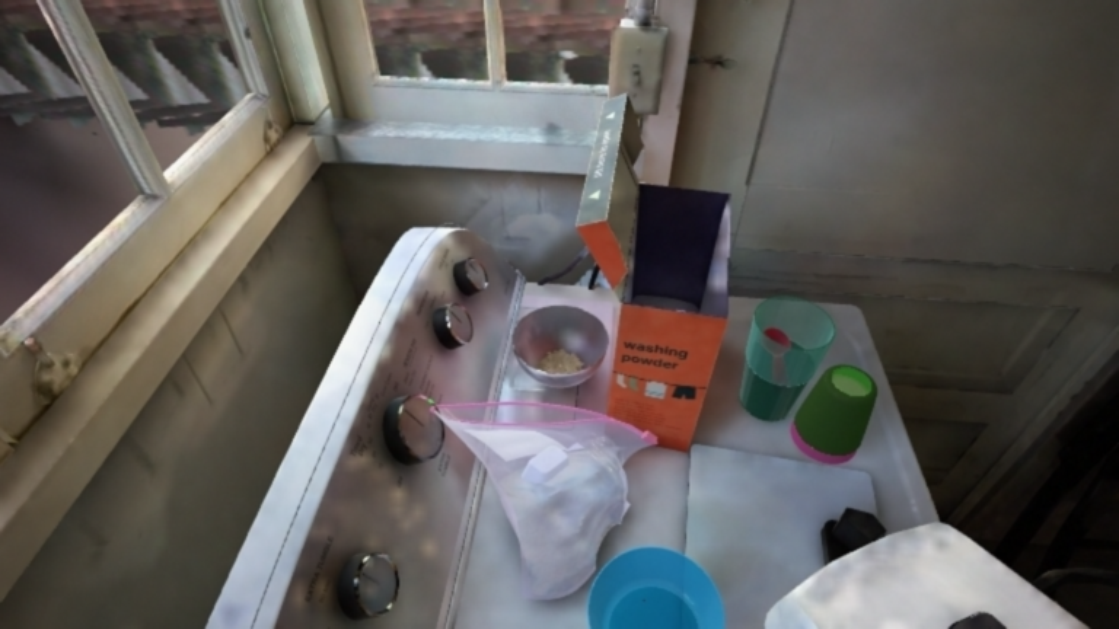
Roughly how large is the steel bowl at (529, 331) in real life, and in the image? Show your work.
True span ≈ 12.0 cm
Opposite edges: (512, 346), (607, 346)
Span in pixels = 607 − 512 = 95 px
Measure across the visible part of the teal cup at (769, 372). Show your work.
True span ≈ 15.3 cm
Opposite edges: (750, 413), (806, 299)
Span in pixels = √((806 − 750)² + (413 − 299)²) = 127 px
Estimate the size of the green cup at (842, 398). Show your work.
True span ≈ 10.5 cm
Opposite edges: (817, 451), (858, 368)
Span in pixels = √((858 − 817)² + (451 − 368)²) = 93 px
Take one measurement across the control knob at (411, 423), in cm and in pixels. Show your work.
True span ≈ 6.5 cm
Opposite edges: (403, 396), (422, 462)
Span in pixels = √((422 − 403)² + (462 − 396)²) = 69 px
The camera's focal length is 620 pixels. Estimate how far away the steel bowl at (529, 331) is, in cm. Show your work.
Depth = focal length × true span / span in pixels = 620 × 12.0 / 95 = 78.3 cm
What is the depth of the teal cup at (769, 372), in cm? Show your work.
Depth = focal length × true span / span in pixels = 620 × 15.3 / 127 = 74.7 cm
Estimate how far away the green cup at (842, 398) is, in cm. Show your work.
Depth = focal length × true span / span in pixels = 620 × 10.5 / 93 = 70.0 cm
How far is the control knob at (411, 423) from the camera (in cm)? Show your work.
Depth = focal length × true span / span in pixels = 620 × 6.5 / 69 = 58.4 cm
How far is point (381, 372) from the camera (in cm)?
60.3
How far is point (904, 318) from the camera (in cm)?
113.6
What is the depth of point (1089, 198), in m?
0.93
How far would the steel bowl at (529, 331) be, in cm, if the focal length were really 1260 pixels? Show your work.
Depth = focal length × true span / span in pixels = 1260 × 12.0 / 95 = 159.2 cm
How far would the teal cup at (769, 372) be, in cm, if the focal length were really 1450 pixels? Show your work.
Depth = focal length × true span / span in pixels = 1450 × 15.3 / 127 = 174.7 cm
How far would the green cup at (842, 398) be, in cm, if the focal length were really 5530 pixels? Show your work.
Depth = focal length × true span / span in pixels = 5530 × 10.5 / 93 = 624.4 cm
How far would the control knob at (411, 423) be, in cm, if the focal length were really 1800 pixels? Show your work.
Depth = focal length × true span / span in pixels = 1800 × 6.5 / 69 = 169.6 cm
